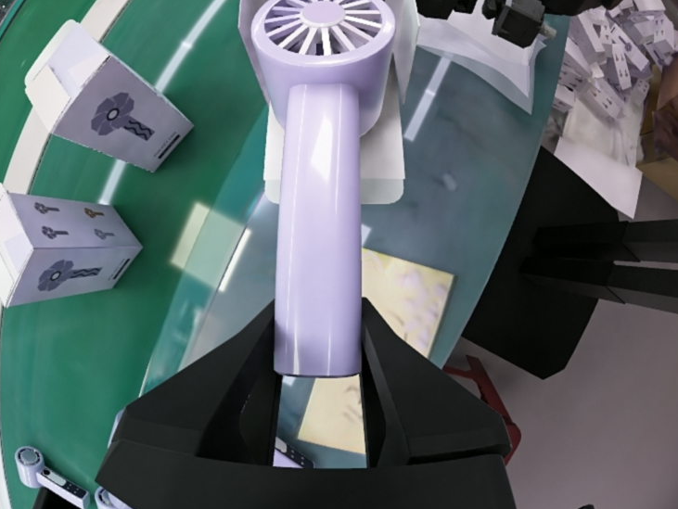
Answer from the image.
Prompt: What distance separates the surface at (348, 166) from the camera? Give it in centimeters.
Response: 10.4

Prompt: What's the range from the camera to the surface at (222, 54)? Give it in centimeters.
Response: 32.4

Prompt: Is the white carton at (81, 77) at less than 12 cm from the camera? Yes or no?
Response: no

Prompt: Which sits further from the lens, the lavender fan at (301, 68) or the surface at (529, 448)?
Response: surface at (529, 448)

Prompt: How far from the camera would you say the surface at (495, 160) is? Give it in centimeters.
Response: 32.4

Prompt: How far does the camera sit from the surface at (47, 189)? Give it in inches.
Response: 12.9

